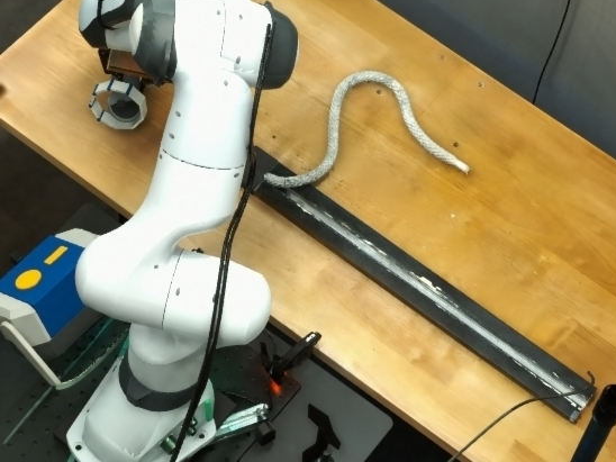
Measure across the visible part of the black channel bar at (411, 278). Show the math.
Real size ≈ 7.1 cm
Edge pixels: (397, 299), (422, 264)
Size in pixels = √((422 - 397)² + (299 - 264)²) = 43 px
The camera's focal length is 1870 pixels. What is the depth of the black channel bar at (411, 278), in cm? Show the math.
Distance = focal length · real size / size in pixels = 1870 · 7.1 / 43 = 308.8 cm
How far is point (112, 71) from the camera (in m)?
2.99
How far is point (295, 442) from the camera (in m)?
2.75
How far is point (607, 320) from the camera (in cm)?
294.9
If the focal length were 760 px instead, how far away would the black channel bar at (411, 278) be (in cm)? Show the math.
Distance = focal length · real size / size in pixels = 760 · 7.1 / 43 = 125.5 cm
